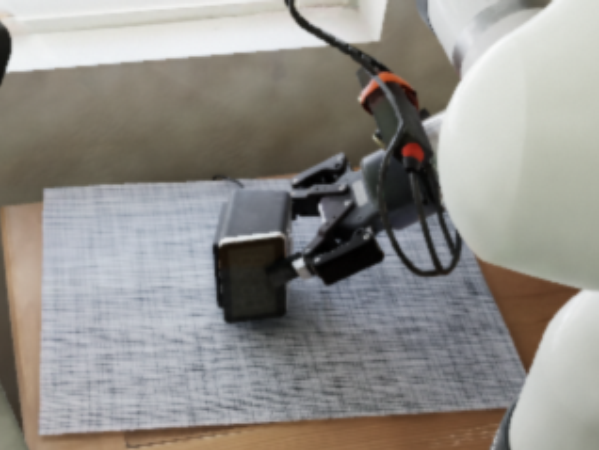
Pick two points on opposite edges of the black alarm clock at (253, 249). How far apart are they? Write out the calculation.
Real size ≈ 12.1 cm
Endpoints: (253, 190), (253, 319)
Apparent size = 319 - 190 = 129 px
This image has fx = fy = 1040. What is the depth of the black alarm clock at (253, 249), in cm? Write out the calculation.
Distance = focal length × real size / apparent size = 1040 × 12.1 / 129 = 97.6 cm
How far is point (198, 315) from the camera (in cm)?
101.2
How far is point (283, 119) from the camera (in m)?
1.220
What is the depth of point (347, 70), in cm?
118.7
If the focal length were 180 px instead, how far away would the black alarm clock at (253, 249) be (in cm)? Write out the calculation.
Distance = focal length × real size / apparent size = 180 × 12.1 / 129 = 16.9 cm
